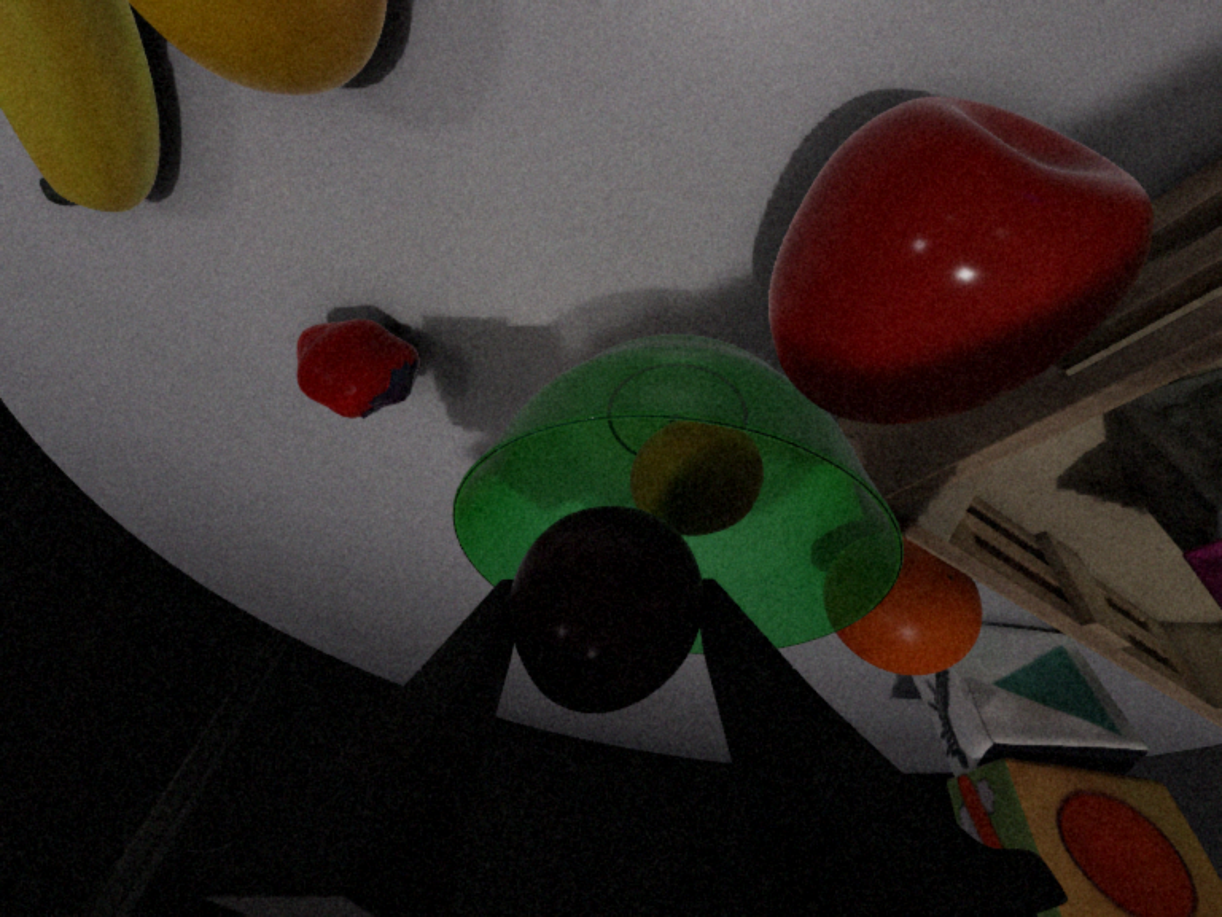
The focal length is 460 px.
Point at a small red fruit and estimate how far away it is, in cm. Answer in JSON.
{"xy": [377, 358], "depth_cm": 18.6}
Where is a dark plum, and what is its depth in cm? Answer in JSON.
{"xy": [616, 605], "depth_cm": 10.2}
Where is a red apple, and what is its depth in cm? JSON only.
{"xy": [891, 234], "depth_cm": 9.4}
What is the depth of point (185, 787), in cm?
69.0
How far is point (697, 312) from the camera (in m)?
0.18
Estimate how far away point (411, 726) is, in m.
0.08
